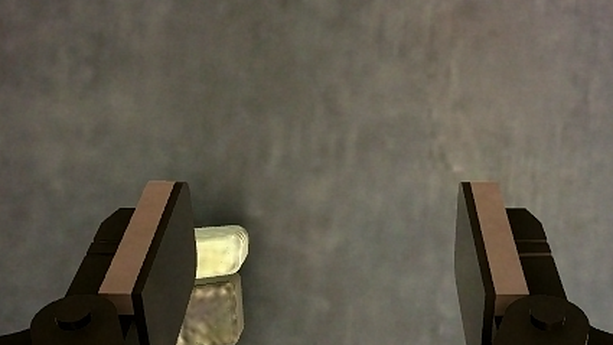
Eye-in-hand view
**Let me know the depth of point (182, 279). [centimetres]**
It's 16.4 cm away.

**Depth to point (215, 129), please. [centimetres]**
Roughly 29.4 cm.

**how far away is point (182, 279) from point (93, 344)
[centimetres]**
I get 4.0 cm.

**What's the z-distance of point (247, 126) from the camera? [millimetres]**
Roughly 294 mm from the viewpoint.

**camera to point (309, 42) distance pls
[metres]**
Maybe 0.290 m.

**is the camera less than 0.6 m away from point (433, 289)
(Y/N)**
Y

